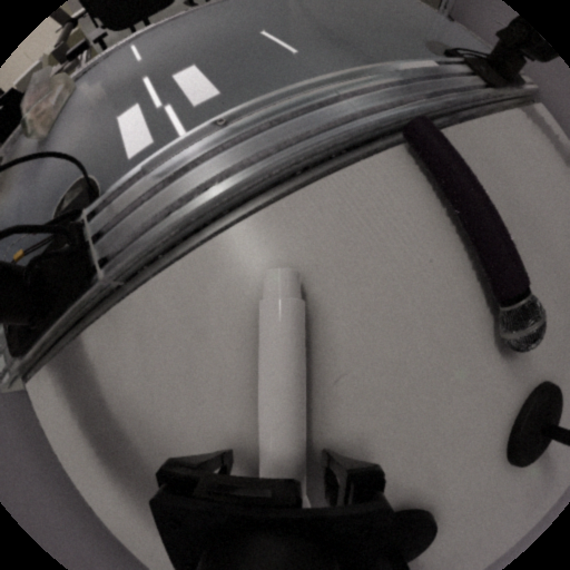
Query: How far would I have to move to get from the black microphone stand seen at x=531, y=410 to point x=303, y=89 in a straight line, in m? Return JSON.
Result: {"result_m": 0.421}
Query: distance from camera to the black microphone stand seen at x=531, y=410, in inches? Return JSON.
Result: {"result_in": 5.7}
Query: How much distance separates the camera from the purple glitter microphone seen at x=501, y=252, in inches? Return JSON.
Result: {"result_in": 5.7}
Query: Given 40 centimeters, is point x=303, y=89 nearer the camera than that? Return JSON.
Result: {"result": true}
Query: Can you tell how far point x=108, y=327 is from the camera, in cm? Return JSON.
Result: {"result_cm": 18.9}
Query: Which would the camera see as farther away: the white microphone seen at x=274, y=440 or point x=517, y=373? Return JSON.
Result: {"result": "point x=517, y=373"}
